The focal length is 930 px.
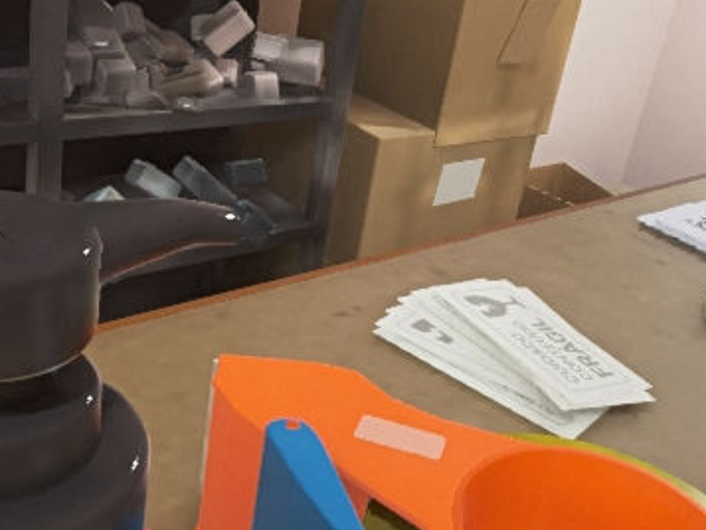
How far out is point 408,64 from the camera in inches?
72.71

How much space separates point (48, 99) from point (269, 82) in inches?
16.58

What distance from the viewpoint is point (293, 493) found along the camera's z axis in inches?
8.94

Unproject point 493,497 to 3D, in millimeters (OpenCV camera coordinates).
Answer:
(39, 63, 254)

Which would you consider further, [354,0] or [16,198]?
[354,0]

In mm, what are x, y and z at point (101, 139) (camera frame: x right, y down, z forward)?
(-496, -250, 1855)

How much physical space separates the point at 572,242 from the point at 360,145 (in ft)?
4.085

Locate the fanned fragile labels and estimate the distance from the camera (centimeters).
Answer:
[481,335], 41.4 centimeters

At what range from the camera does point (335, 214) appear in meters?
1.866

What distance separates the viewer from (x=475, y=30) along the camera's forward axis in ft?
5.788

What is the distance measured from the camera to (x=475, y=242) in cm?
52.6

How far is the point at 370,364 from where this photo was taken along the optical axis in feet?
1.283

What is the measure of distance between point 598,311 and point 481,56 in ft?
4.634

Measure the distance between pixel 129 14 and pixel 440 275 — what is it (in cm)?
114.1

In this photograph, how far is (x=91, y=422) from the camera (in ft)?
0.345

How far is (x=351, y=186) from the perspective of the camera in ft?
5.954

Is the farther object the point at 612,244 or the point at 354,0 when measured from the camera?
the point at 354,0
